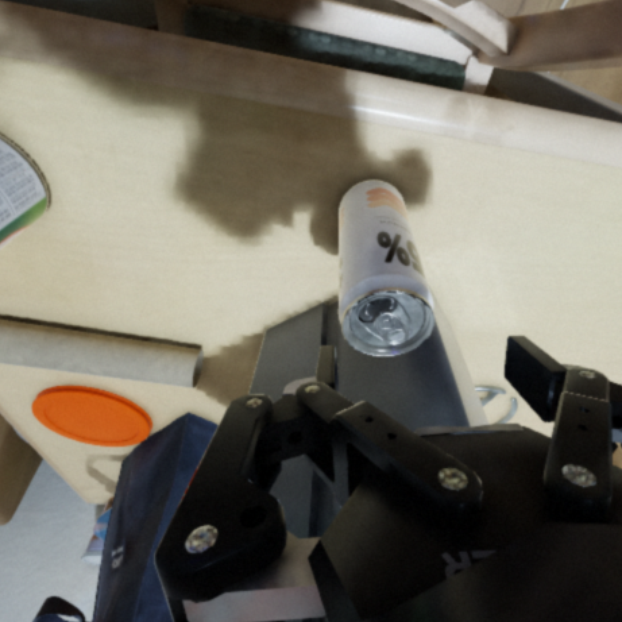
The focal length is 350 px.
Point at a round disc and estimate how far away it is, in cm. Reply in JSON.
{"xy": [118, 429], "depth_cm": 54.5}
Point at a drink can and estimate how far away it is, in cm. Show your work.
Pixel: (373, 324)
Opposite edges: (338, 267), (423, 267)
Apparent size = 423 − 338 = 85 px
Real size ≈ 5.3 cm
Depth = focal length × real size ÷ apparent size = 350 × 5.3 ÷ 85 = 21.8 cm
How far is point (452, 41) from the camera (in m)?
0.48
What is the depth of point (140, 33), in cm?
23.3
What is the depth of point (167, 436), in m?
0.53
